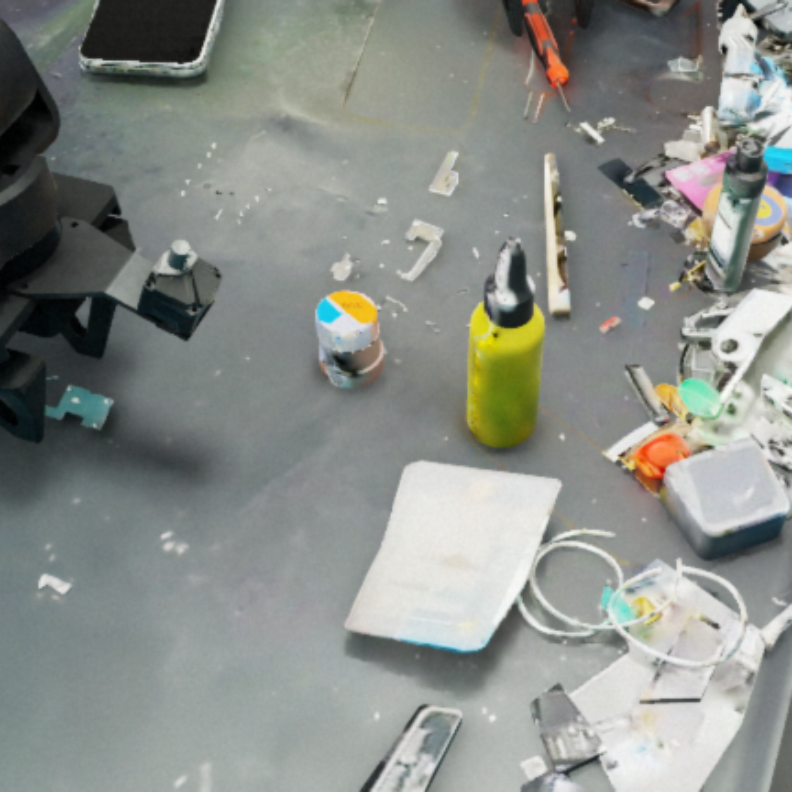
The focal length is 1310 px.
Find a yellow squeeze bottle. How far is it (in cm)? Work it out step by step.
Pixel: (497, 396)
Endpoints: (467, 373), (540, 375)
Size in pixels = √((540 - 467)² + (375 - 373)²) = 73 px
True size ≈ 3.5 cm
Depth = focal length · true size / size in pixels = 1310 · 3.5 / 73 = 62.8 cm
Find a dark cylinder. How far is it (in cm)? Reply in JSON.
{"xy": [748, 176], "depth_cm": 66.7}
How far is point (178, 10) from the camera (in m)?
0.84
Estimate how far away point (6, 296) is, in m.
0.55
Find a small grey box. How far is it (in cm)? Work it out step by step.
Pixel: (730, 497)
Endpoints: (672, 520), (778, 480)
Size in pixels = √((778 - 672)² + (520 - 480)²) = 113 px
True size ≈ 5.4 cm
Depth = focal length · true size / size in pixels = 1310 · 5.4 / 113 = 62.6 cm
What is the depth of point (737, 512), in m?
0.61
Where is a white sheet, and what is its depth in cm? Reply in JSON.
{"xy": [481, 569], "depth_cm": 57.7}
